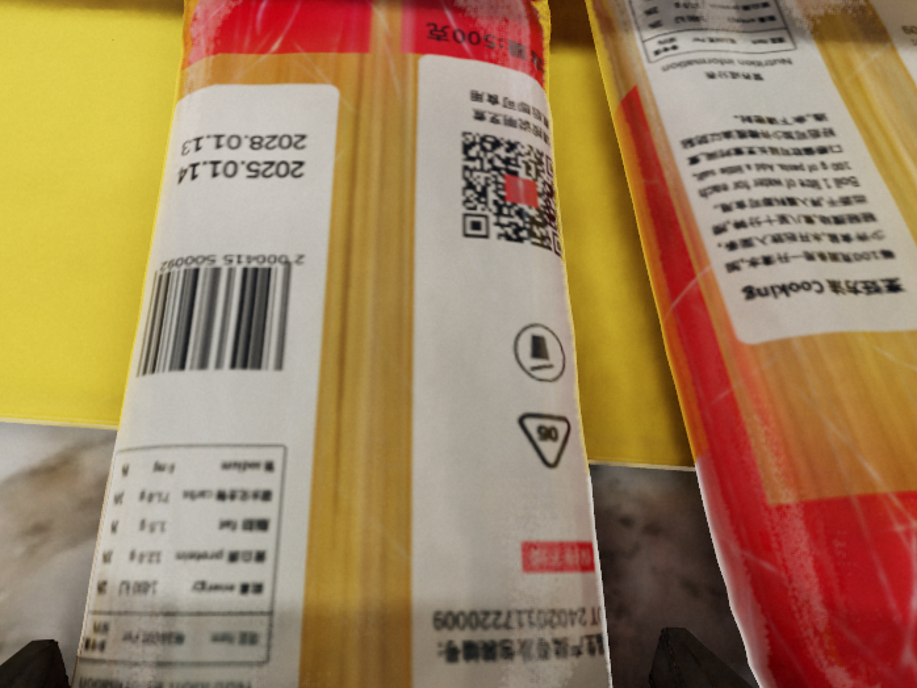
1. Is the surface at (x=721, y=141) left or right of the gripper, and by how much (millimetres)?
Should be 68 mm to the right.
2. Which way is the surface at (x=26, y=222) from the gripper, left or right?
Left, as far as I can tell.
3. To aim the TCP right at the surface at (x=26, y=222), is that up or down in the image?
Up from the camera's view.
4. What is the up/down distance the TCP must travel in the tool frame to align with the surface at (x=721, y=141) (millimetres)?
71 mm up.
